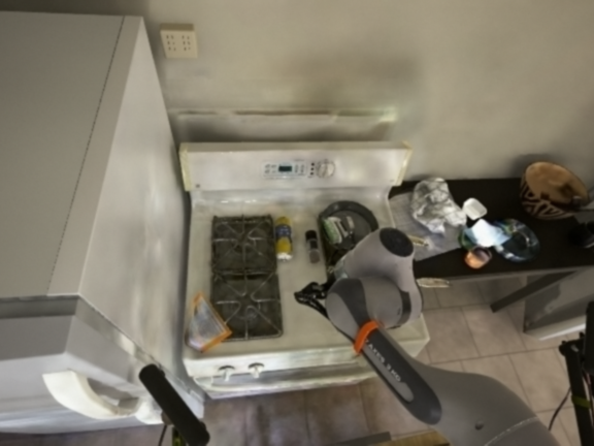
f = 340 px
* **measured distance the white checked cloth @ (430, 194) to the can @ (287, 234):** 0.747 m
* **viewer distance to the white checked cloth @ (430, 194):** 1.543 m
* **the can @ (287, 234) camera range:** 1.176 m
* **distance between the spot at (585, 108) and the spot at (110, 255):** 1.800 m
* **the spot at (481, 65) distance from viewpoint:** 1.175 m
* **lens-to-spot at (543, 285) distance:** 1.799 m
* **deeper object, the spot at (107, 125) vs the spot at (585, 108):** the spot at (585, 108)
* **the spot at (284, 318) distance to camera:** 1.079 m
